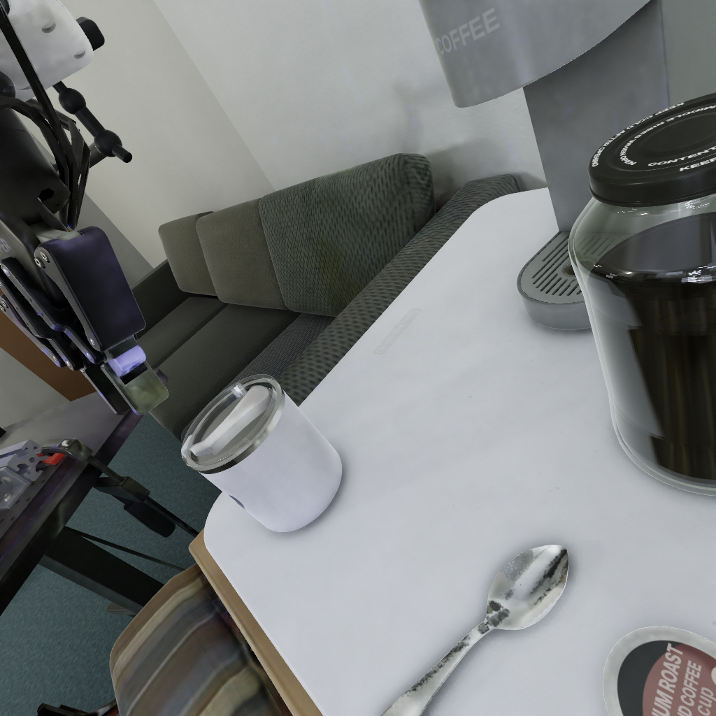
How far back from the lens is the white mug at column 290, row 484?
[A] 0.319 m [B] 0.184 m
A
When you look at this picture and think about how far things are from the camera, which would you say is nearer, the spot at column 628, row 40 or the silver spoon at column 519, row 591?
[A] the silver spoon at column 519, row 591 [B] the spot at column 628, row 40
A
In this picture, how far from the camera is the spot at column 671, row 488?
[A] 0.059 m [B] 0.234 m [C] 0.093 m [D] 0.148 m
B
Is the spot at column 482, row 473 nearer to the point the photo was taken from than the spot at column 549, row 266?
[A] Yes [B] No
A
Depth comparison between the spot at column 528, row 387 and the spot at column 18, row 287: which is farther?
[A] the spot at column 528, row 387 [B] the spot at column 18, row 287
A
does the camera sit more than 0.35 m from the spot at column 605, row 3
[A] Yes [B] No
B
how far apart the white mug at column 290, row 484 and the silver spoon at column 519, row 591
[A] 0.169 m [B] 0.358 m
A
